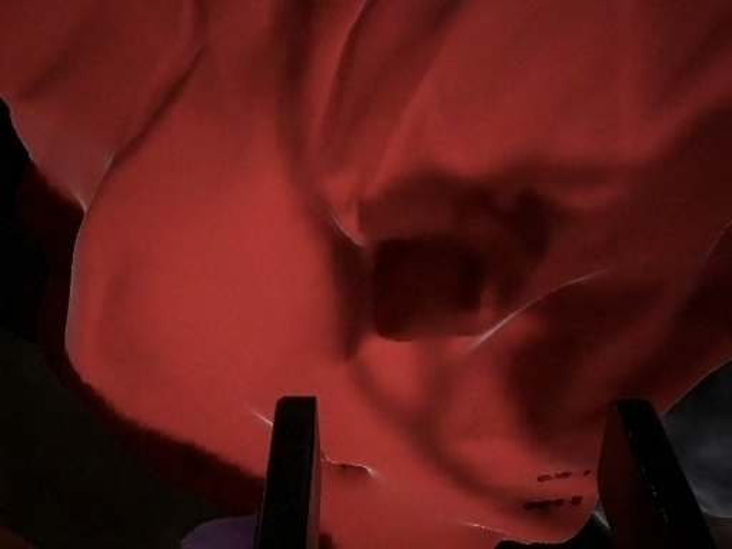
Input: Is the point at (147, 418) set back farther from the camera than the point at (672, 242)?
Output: yes
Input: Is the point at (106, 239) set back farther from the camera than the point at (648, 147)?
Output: yes
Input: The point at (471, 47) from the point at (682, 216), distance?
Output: approx. 57 mm
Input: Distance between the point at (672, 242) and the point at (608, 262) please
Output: approx. 15 mm
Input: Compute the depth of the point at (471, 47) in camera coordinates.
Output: approx. 173 mm
